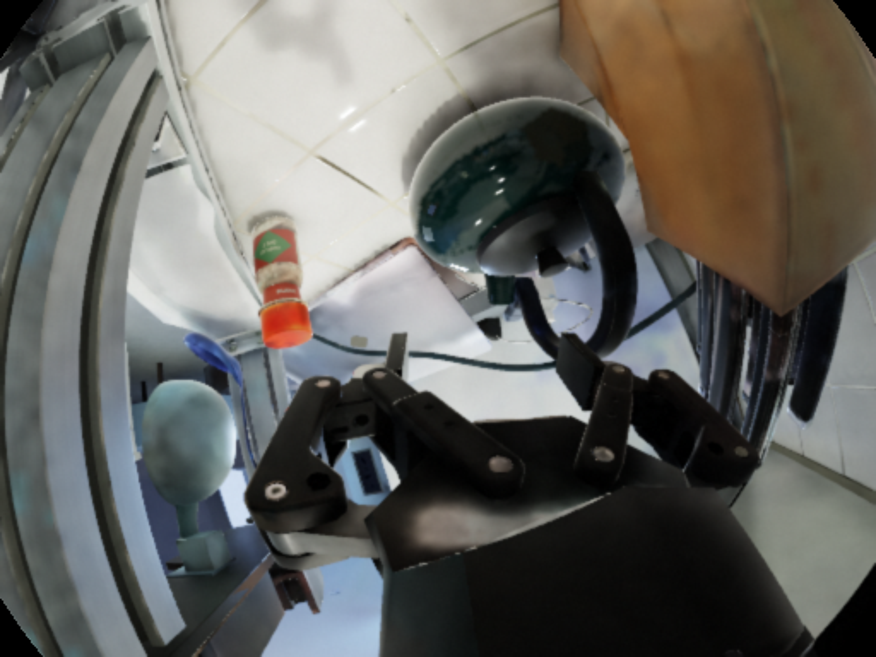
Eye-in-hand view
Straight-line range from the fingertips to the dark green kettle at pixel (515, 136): one hundred thirty-eight millimetres.
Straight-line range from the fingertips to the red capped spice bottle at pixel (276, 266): one hundred ninety-four millimetres.
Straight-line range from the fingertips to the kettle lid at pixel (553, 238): one hundred forty-one millimetres.
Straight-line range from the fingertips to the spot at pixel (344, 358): four hundred twenty-nine millimetres.
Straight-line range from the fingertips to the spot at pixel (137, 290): three hundred sixty millimetres.
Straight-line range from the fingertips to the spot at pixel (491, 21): two hundred two millimetres.
